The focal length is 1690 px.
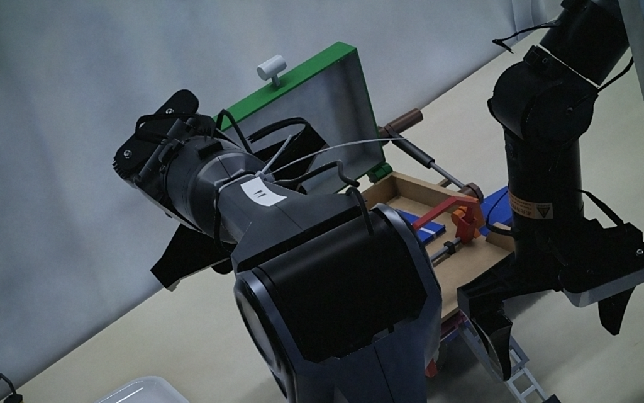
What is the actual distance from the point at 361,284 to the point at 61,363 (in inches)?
38.20

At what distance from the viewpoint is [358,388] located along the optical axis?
886 mm

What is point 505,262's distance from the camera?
1.37m

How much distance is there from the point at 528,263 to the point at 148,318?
602 millimetres

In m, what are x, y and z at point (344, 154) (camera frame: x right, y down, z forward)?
(0.022, -0.046, 1.639)

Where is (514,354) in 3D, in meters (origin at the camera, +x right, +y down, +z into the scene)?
(0.167, 0.133, 1.467)

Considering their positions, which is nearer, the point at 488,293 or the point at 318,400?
the point at 318,400

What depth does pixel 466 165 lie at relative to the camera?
74.98 inches

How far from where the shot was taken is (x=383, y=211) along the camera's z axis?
901mm

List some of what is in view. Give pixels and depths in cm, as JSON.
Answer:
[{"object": "red bent bar", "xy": [470, 215], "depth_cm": 149.5}, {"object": "strut", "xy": [418, 155], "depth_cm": 161.8}]

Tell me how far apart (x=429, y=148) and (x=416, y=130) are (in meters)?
0.06

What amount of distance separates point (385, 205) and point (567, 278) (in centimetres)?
39.8

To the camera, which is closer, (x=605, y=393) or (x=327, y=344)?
(x=327, y=344)

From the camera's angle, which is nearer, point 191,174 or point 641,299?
point 191,174

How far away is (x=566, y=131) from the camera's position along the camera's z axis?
49.94 inches

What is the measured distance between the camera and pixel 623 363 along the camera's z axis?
1501mm

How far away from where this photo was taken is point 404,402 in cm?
90.0

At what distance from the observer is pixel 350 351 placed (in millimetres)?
933
